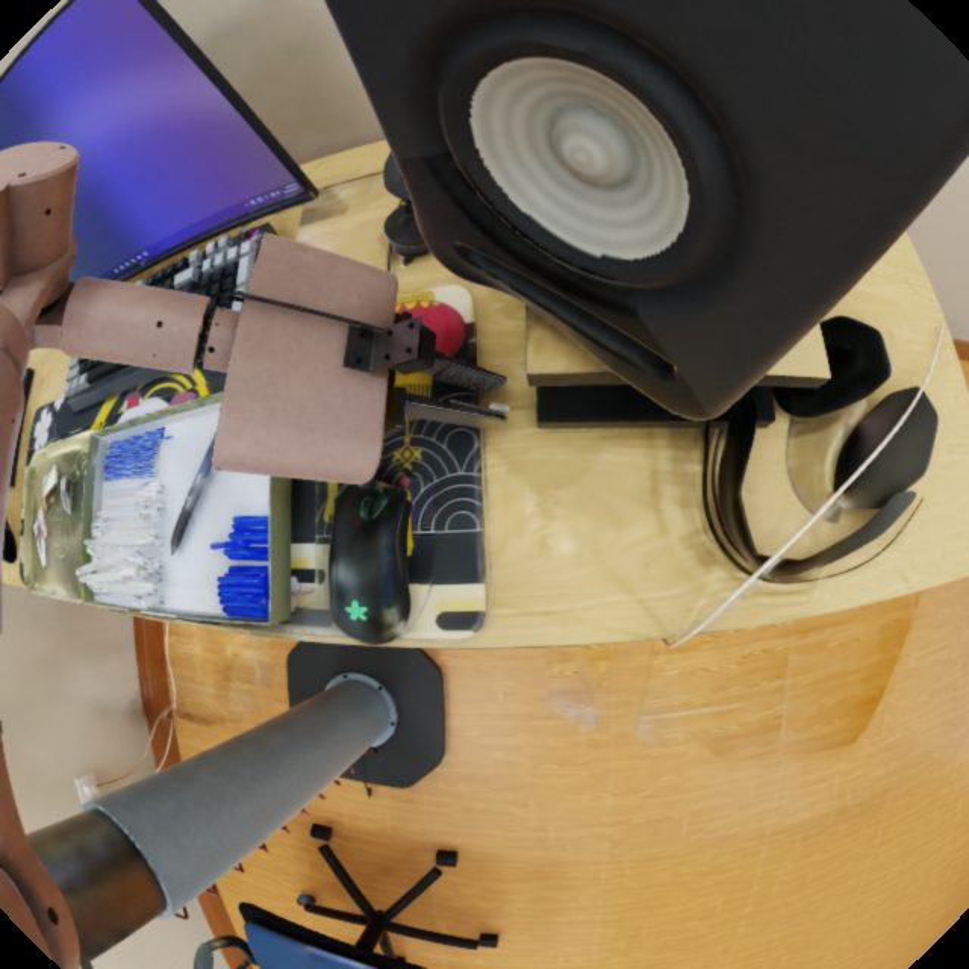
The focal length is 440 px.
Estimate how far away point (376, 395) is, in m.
0.25
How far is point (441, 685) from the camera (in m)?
1.00
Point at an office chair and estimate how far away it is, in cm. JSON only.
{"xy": [262, 925], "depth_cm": 59.5}
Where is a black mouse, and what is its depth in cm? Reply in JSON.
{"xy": [373, 518], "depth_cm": 31.9}
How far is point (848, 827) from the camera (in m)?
0.74
